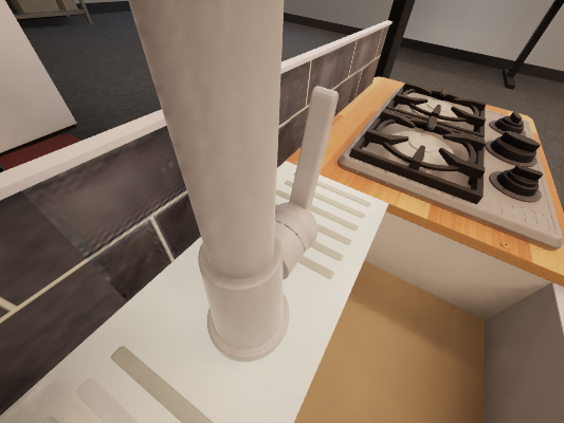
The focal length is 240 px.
the tap spout at (231, 89) or the point at (230, 280) farther away: point at (230, 280)
the point at (302, 190) observed depth (cm): 13.6
the knob at (506, 148) range from camera (cm): 27.6
the tap lever at (325, 98) observed depth (cm): 10.7
distance the tap spout at (231, 89) to the knob at (506, 148) (cm): 36.5
depth offset the point at (413, 132) relative to the point at (217, 179) (cm): 24.2
